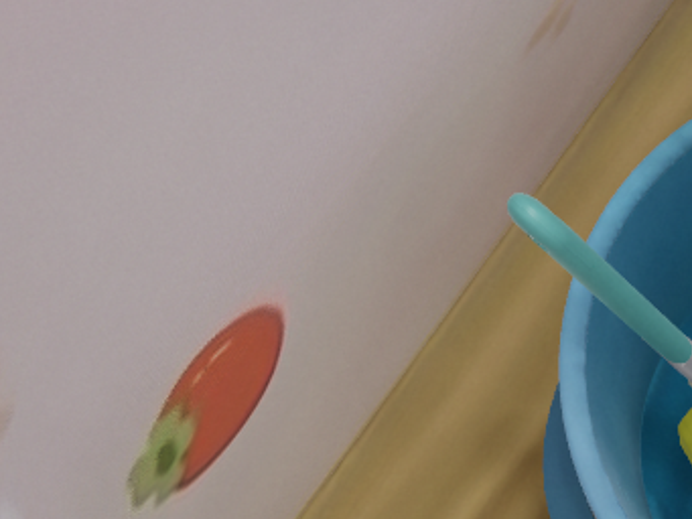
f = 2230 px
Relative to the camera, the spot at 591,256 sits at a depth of six hundred fifty-one millimetres.
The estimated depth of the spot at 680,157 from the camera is seven hundred twenty-eight millimetres.
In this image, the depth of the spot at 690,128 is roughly seven hundred thirty millimetres.
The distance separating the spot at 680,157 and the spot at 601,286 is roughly eighty-five millimetres.
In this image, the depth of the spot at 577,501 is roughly seven hundred thirty-five millimetres.
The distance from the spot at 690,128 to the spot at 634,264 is fifty-four millimetres.
